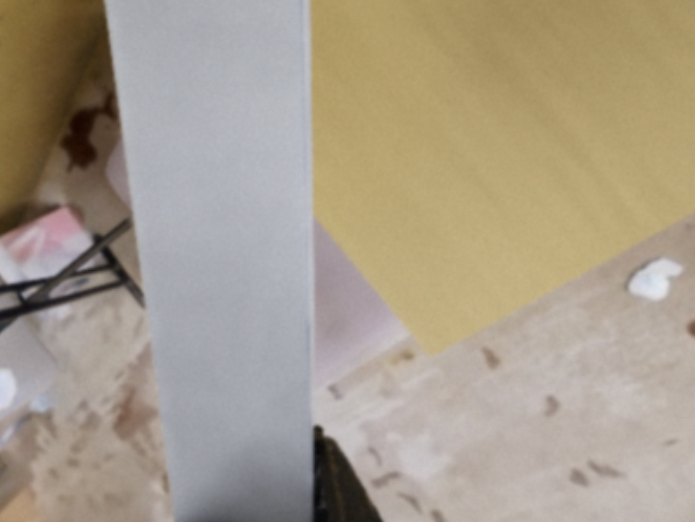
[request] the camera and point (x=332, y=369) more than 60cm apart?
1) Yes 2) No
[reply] 1) Yes
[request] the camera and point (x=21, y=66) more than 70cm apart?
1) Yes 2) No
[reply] 1) Yes
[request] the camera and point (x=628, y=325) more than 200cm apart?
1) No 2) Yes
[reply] 1) No
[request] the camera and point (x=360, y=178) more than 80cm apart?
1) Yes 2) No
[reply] 2) No
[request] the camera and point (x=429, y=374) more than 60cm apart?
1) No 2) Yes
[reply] 2) Yes
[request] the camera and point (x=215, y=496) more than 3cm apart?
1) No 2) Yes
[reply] 2) Yes
